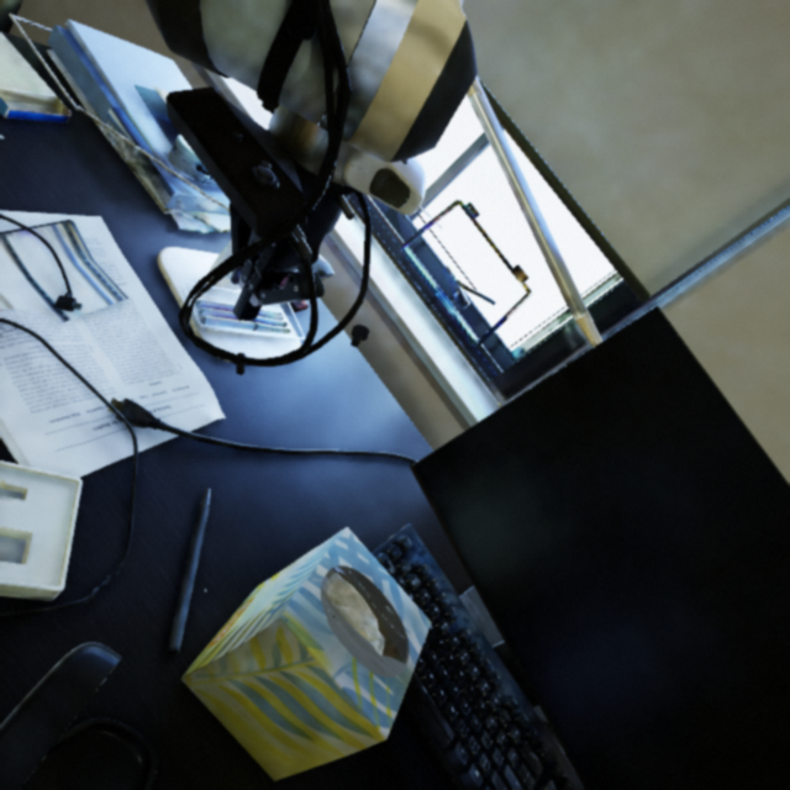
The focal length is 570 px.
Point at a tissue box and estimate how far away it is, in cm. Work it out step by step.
Location: (328, 710)
Opposite edges: (237, 740), (402, 588)
Span in the image = sqrt((402 - 237)^2 + (740 - 588)^2) = 224 px
Real span: about 16.8 cm
Depth = focal length * real span / span in the image = 570 * 16.8 / 224 = 42.8 cm
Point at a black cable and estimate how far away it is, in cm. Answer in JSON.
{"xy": [136, 456], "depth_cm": 51.4}
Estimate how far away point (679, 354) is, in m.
0.525
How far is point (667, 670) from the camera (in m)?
0.531
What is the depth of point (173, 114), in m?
0.409
